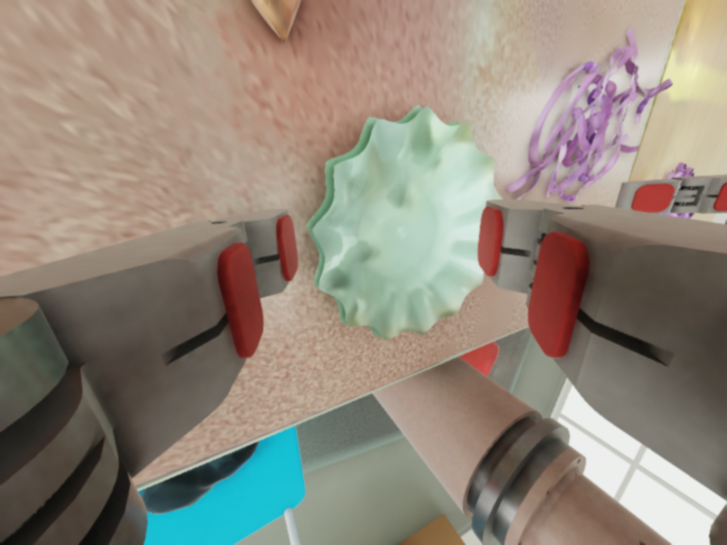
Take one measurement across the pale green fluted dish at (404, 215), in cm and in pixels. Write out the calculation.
Physical size ≈ 17.5 cm
Edge pixels: (373, 327), (443, 123)
Apparent size = √((443 − 373)² + (327 − 123)²) = 216 px
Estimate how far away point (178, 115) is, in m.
0.151
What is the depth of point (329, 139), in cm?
19.7
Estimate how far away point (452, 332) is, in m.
0.346
